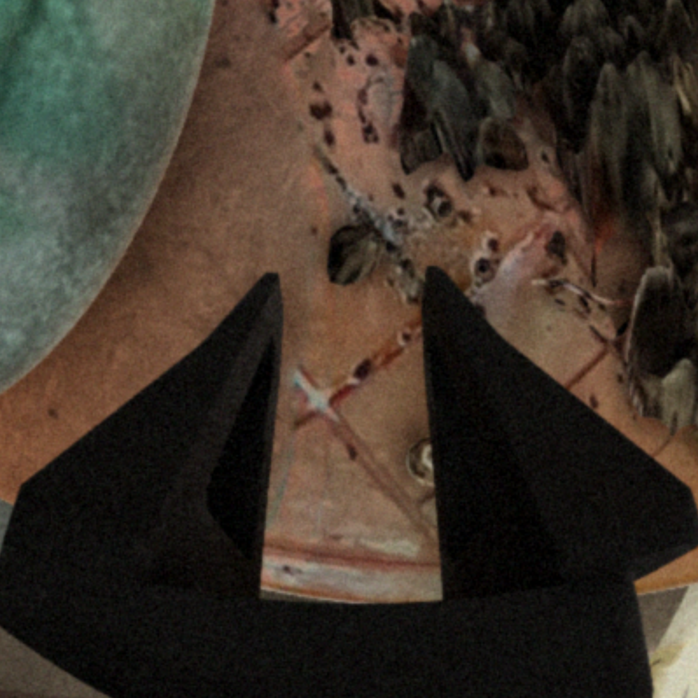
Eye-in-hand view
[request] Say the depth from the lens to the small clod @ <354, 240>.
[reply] 0.134m
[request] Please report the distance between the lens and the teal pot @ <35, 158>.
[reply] 0.066m
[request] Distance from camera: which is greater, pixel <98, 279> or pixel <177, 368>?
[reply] pixel <98, 279>
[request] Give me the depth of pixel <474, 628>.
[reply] 0.042m
